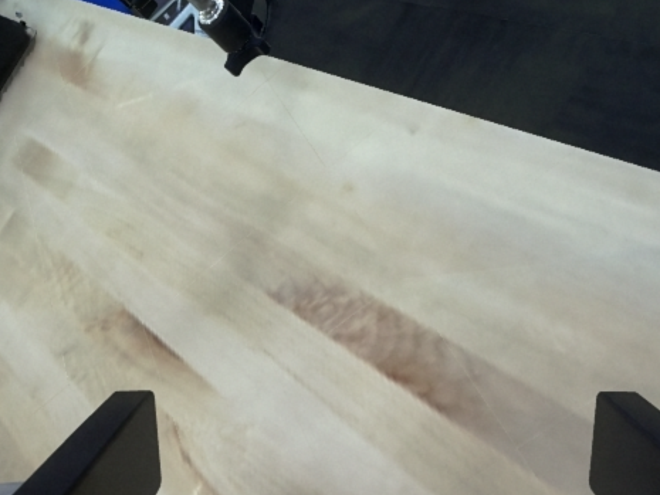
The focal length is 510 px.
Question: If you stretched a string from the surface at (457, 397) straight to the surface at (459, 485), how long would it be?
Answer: Measured in 3D, the distance from the surface at (457, 397) to the surface at (459, 485) is 51 mm.

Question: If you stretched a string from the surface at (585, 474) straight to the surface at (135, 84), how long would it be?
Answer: Measured in 3D, the distance from the surface at (585, 474) to the surface at (135, 84) is 576 mm.

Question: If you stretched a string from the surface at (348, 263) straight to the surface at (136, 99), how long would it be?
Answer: Measured in 3D, the distance from the surface at (348, 263) to the surface at (136, 99) is 352 mm.

